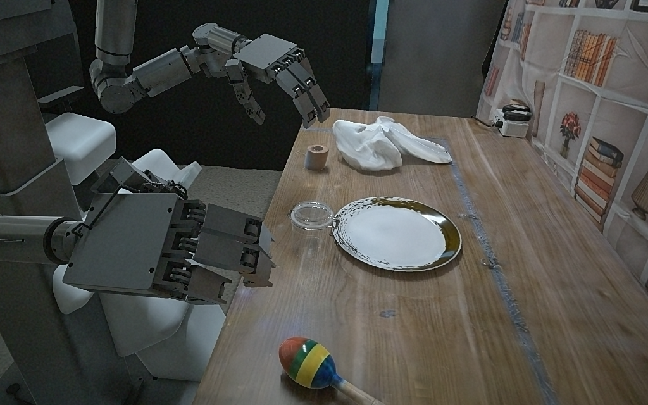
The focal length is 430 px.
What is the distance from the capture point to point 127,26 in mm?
929

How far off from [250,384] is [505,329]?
0.405m

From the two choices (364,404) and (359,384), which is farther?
(359,384)

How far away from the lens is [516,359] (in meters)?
0.634

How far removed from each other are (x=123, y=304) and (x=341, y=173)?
59.0 centimetres

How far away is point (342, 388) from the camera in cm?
55.3

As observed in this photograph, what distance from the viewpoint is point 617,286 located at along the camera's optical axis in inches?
30.76

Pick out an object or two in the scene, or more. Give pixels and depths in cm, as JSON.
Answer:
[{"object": "white plate", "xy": [395, 241], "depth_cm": 86.8}, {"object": "tape roll", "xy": [313, 157], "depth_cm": 109.5}, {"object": "white power strip", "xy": [512, 130], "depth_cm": 136.7}, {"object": "white cloth", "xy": [368, 155], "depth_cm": 112.2}, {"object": "clear jar", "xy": [305, 230], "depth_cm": 77.5}]

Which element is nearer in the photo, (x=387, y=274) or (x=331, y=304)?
(x=331, y=304)

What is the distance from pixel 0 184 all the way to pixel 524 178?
1.128 m

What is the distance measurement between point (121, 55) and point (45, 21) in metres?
0.371

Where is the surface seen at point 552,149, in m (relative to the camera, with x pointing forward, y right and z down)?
(1.174, 0.627, -0.145)

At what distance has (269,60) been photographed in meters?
0.840

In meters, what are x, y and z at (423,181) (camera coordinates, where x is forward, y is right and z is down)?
(1.100, 0.256, -0.054)

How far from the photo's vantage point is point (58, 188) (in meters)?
0.729

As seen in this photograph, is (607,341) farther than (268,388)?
Yes

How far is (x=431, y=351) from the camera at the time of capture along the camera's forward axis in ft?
2.102

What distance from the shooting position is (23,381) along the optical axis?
107.4 cm
